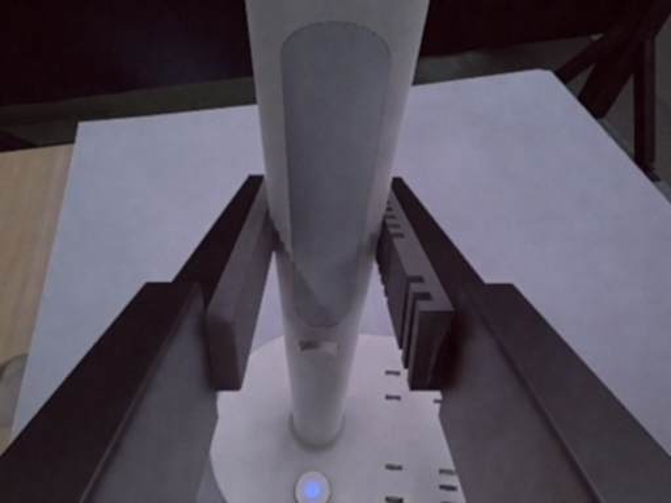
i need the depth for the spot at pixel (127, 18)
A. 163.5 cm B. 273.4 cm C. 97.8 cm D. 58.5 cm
C. 97.8 cm
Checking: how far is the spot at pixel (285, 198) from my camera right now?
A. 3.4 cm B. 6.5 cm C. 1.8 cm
B. 6.5 cm
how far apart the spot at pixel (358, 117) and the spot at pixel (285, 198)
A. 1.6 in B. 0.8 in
B. 0.8 in
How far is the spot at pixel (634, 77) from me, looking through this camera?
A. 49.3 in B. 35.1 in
A. 49.3 in
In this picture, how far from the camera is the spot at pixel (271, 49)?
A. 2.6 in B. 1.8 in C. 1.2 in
B. 1.8 in
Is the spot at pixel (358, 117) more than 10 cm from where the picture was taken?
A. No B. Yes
A. No
